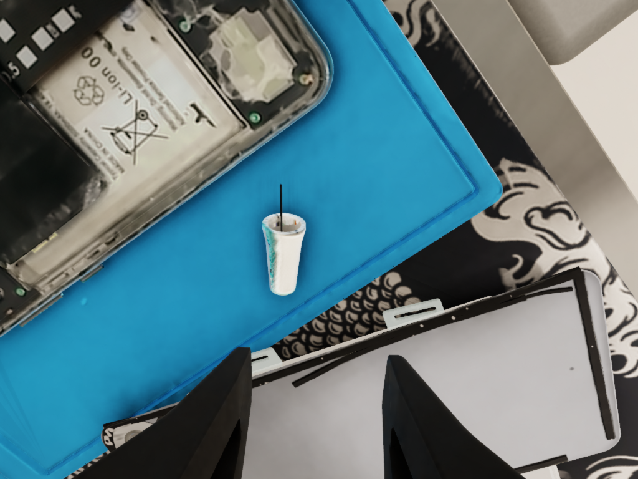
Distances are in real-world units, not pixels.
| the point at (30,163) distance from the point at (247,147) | 5.4 centimeters |
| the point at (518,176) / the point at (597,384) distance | 6.8 centimeters |
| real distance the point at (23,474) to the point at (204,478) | 15.9 centimeters |
